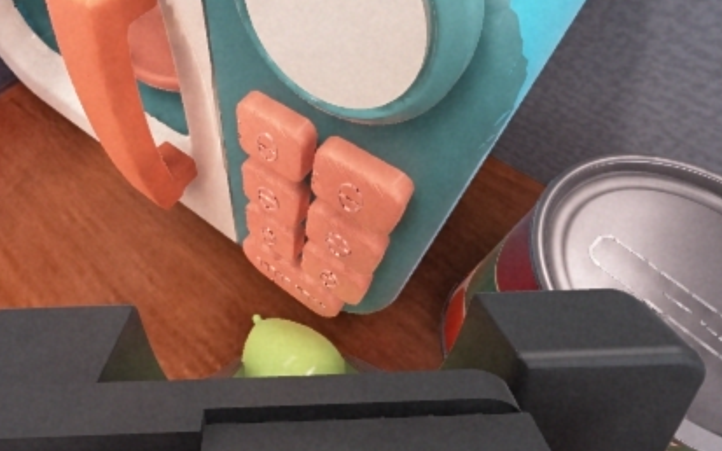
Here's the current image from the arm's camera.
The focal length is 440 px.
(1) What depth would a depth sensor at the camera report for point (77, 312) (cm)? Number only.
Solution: 4.8
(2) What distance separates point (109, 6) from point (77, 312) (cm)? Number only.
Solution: 6.4
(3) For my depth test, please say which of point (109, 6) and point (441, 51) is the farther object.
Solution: point (109, 6)
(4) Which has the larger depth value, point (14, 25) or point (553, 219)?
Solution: point (14, 25)
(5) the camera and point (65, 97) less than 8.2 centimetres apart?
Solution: no
